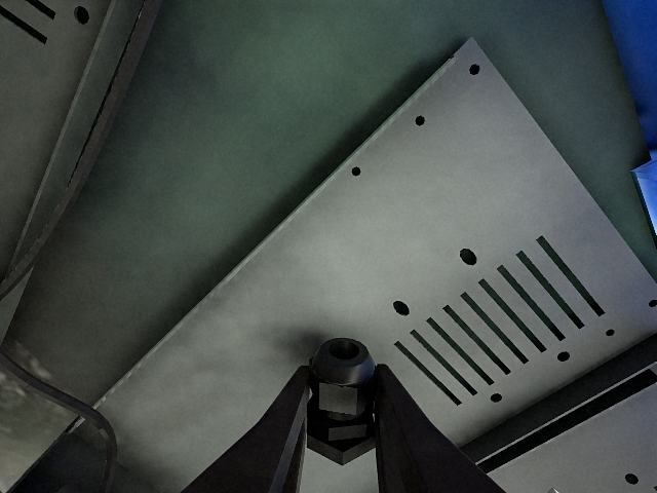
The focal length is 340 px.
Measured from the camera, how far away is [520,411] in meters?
0.124

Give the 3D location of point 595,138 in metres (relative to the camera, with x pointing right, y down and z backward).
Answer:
(0.077, -0.031, -0.097)

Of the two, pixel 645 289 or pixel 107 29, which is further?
pixel 645 289

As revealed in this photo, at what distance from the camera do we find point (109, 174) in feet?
0.358

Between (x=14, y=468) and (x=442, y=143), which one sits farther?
(x=14, y=468)

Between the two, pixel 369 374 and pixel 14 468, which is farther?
pixel 14 468

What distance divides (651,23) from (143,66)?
0.424ft

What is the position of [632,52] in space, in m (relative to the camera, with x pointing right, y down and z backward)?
(0.077, -0.049, -0.086)

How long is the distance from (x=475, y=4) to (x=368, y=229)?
0.066m

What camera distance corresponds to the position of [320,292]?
113 millimetres

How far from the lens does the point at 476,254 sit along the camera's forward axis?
0.105 meters

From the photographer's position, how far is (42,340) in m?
0.133

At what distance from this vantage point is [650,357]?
0.349 feet

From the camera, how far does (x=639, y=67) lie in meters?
0.086

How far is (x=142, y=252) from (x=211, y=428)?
7.6 centimetres

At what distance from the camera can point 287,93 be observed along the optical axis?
3.86 inches

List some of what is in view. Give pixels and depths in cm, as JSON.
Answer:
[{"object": "black cable gland", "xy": [331, 426], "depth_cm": 9.5}]

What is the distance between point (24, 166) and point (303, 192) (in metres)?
0.086
